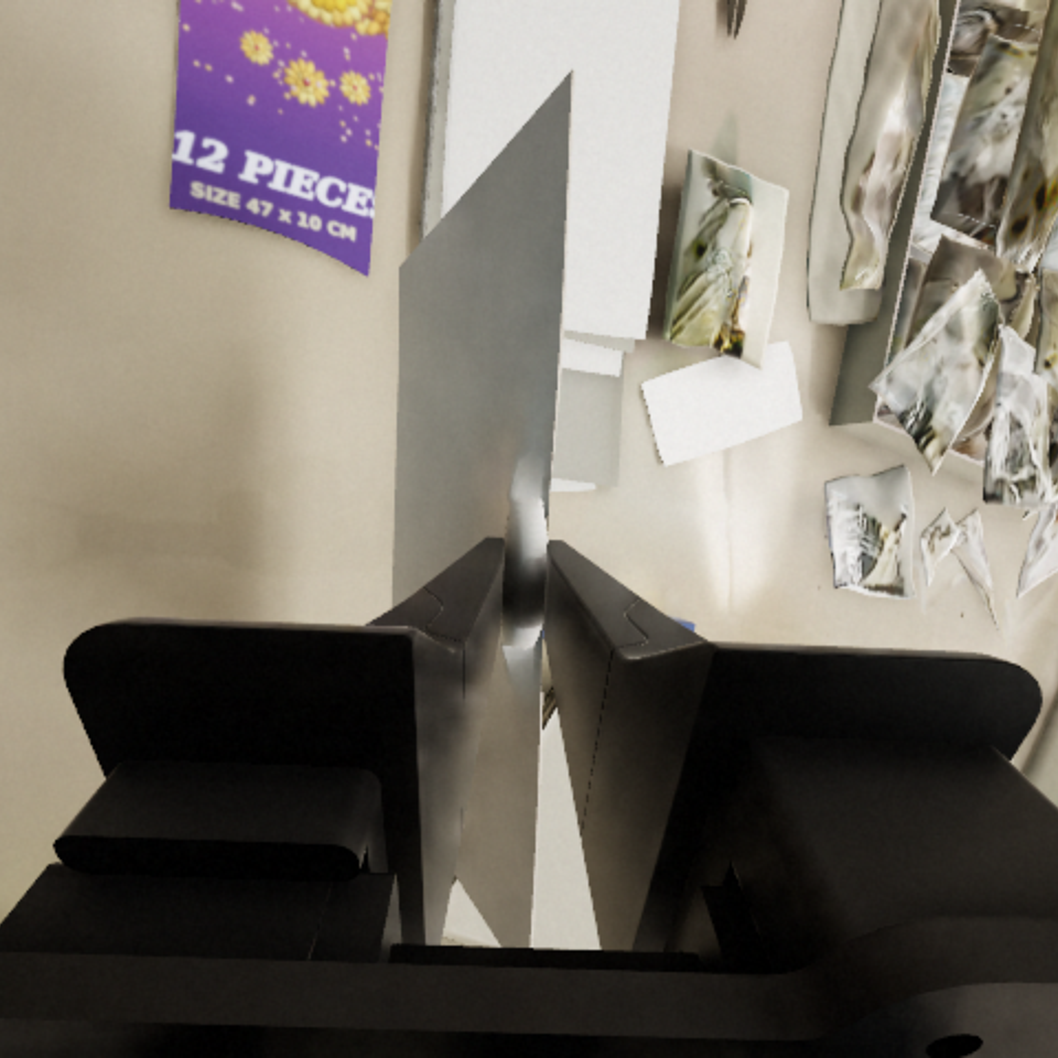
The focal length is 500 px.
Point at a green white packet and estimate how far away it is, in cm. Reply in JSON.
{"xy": [726, 219], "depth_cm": 31.5}
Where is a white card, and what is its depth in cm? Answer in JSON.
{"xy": [717, 391], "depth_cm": 35.3}
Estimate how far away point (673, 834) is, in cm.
4.9
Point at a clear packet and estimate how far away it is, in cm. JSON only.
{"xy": [884, 173], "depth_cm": 35.1}
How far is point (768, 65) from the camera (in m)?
0.35
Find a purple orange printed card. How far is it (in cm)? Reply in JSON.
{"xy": [254, 153], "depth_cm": 23.9}
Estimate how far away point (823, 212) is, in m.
0.37
